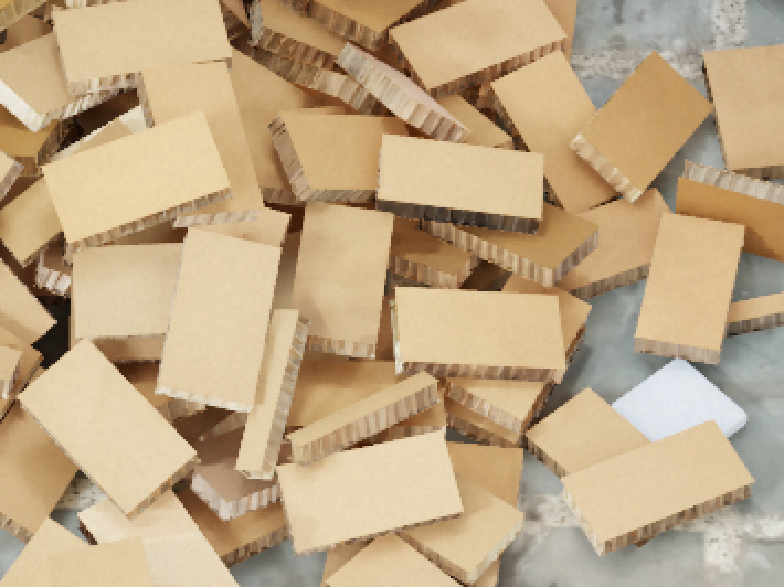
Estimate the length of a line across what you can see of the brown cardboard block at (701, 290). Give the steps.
Physical span: about 9.6 cm
Edge pixels: (647, 279), (732, 297)
Span in the image = sqrt((732 - 647)^2 + (297 - 279)^2) = 87 px
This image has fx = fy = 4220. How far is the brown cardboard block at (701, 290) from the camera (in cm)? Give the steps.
Depth = focal length * physical span / span in the image = 4220 * 9.6 / 87 = 465.7 cm
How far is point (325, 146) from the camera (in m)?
4.581
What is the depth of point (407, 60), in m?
4.785
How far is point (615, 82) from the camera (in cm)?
488.2
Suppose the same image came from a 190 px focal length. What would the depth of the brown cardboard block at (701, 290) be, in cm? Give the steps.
Depth = focal length * physical span / span in the image = 190 * 9.6 / 87 = 21.0 cm
